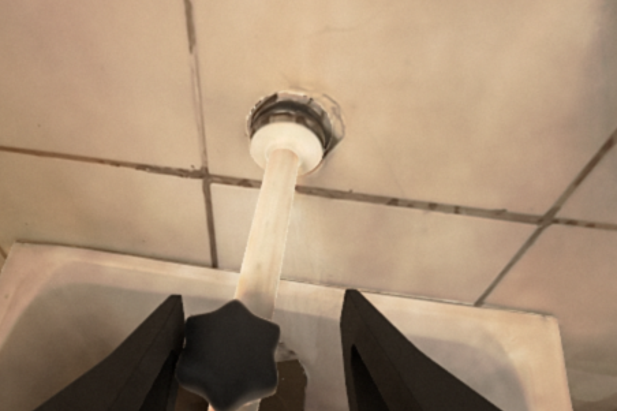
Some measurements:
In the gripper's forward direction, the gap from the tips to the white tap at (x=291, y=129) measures 0.12 meters.
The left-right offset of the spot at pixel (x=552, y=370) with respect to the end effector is 0.22 meters right.
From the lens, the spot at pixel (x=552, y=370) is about 0.31 meters away.
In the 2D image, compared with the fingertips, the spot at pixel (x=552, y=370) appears lower.
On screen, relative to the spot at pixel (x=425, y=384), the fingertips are higher.
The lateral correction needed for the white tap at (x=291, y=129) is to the right.
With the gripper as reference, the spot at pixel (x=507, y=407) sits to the right.
